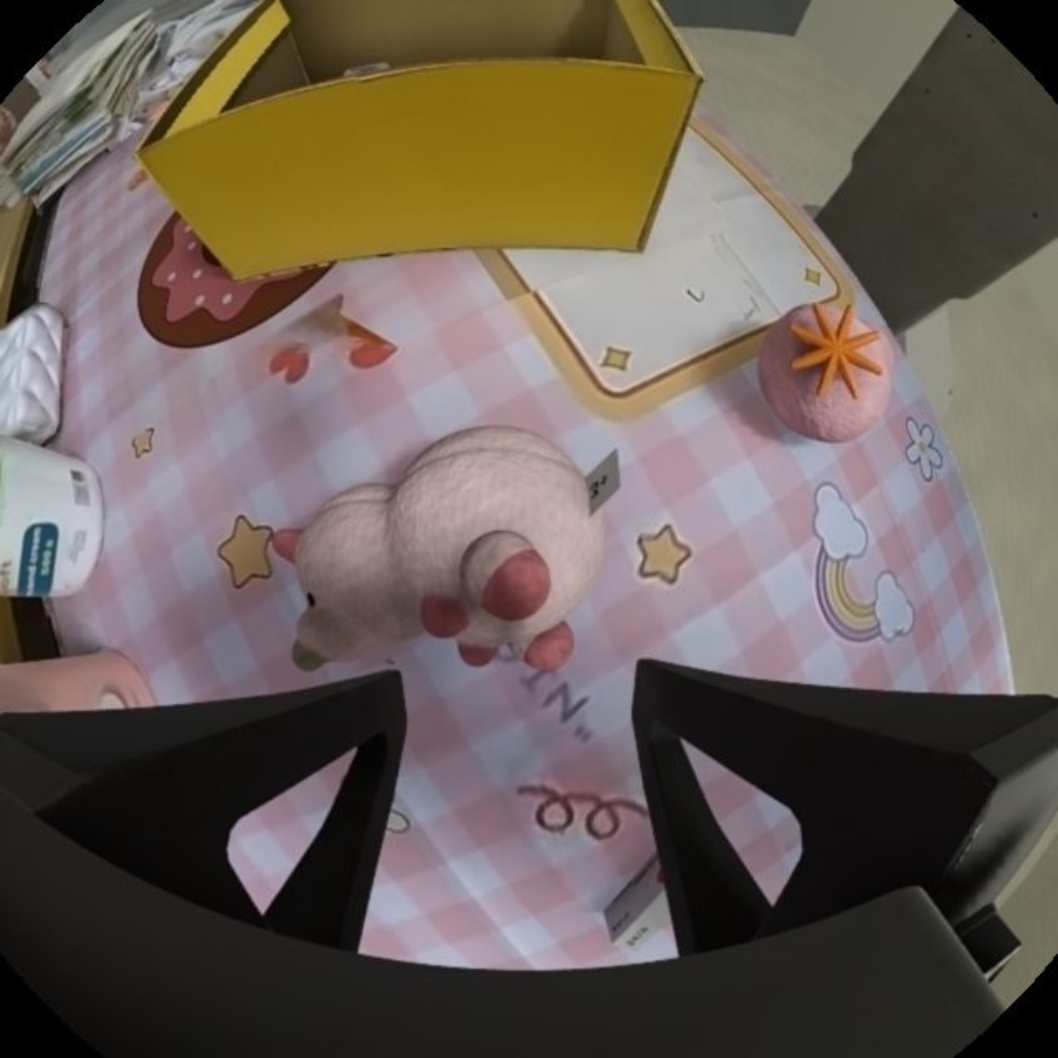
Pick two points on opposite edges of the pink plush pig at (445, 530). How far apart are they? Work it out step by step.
Real span ≈ 6.2 cm
Endpoints: (445, 436), (445, 637)
Span in pixels = 637 - 436 = 201 px
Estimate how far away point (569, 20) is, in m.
0.19
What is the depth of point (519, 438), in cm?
14.4
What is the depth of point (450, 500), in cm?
13.0
